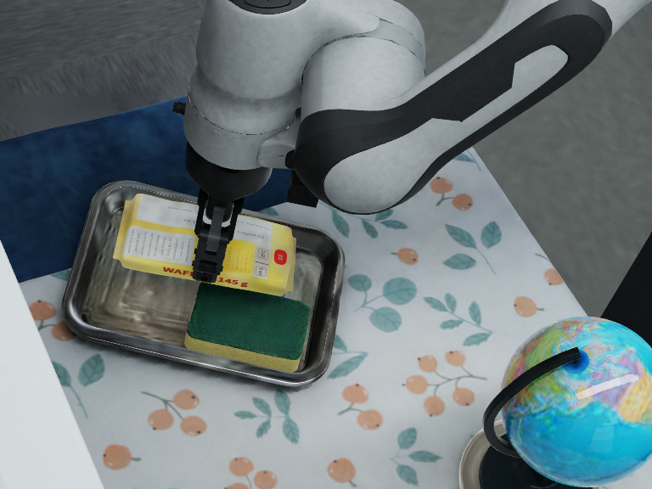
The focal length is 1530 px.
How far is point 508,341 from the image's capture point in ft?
4.89

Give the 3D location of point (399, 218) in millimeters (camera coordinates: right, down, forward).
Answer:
(75, -26, 1556)

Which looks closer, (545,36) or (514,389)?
(545,36)

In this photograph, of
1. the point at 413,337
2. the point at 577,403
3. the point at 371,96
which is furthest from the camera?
the point at 413,337

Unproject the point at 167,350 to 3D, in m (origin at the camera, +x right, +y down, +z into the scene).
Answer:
(-0.143, 0.096, 1.384)

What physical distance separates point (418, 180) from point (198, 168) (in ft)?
0.73

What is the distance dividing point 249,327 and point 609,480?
36.1cm

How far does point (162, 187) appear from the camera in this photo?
152.3cm

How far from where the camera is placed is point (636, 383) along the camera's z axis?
1.21m

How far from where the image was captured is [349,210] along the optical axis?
114.4 cm

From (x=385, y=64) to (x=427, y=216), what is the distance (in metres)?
0.44

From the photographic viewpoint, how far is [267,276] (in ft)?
4.52

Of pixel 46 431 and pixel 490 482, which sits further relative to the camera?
pixel 490 482

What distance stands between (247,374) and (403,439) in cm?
15.6

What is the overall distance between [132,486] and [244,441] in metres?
0.11

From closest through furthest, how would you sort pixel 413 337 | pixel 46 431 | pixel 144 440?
pixel 46 431 < pixel 144 440 < pixel 413 337

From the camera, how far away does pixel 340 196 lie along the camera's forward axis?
1126 millimetres

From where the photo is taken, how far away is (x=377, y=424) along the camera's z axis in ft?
4.61

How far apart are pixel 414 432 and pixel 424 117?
41.9 cm

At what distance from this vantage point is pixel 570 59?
105.7cm

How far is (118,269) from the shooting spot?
1.45 meters

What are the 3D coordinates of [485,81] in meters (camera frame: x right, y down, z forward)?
(0.111, -0.114, 1.063)

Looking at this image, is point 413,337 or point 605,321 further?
point 413,337
